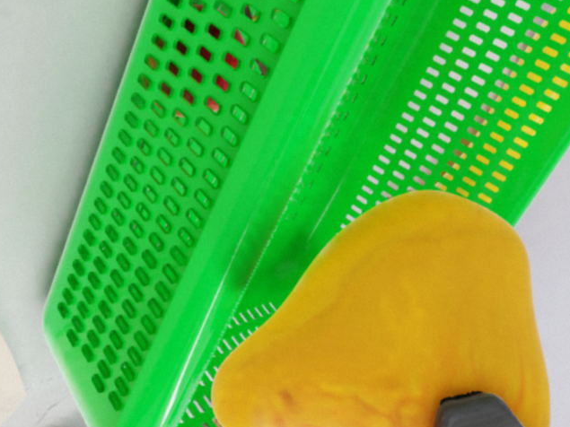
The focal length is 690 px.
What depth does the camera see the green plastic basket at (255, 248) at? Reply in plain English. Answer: The range from the camera to the green plastic basket at (255, 248) is 175 mm.
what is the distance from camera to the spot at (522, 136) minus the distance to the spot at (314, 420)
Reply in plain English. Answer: How much farther the spot at (522, 136) is than the spot at (314, 420) from the camera: 219 mm.
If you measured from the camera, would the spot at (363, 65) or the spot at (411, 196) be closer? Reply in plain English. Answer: Of the spot at (411, 196) and the spot at (363, 65), the one nearer the lens is the spot at (411, 196).
